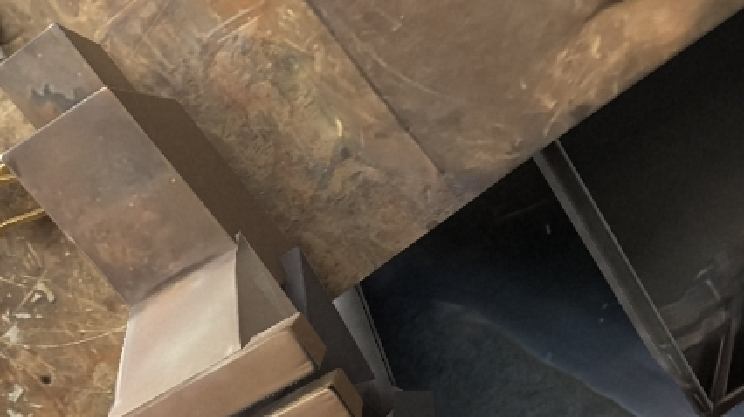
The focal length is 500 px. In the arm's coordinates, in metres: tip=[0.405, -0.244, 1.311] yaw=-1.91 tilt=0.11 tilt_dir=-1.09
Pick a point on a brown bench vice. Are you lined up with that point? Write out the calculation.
Brown bench vice: pixel (198, 320)
Going straight down, the gripper lands at: (384, 177)
Offset right in the image ≈ -0.099 m
Offset up in the image ≈ -0.001 m
Image right, in the arm's axes = (cos(yaw), sin(yaw)) = (cos(-1.91), sin(-1.91)) = (-0.333, -0.943)
Image up, in the arm's axes = (-sin(yaw), cos(yaw)) = (0.943, -0.333)
Move = offset right · image right + offset up · image up = -0.099 · (-0.333, -0.943) + (-0.001) · (0.943, -0.333) = (0.032, 0.094) m
Goal = tip + move = (0.405, -0.244) + (0.032, 0.094) = (0.437, -0.150) m
Distance to move = √(0.032² + 0.094²) = 0.099 m
Lined up (within 0.02 m)? 0.099 ≥ 0.02, so no
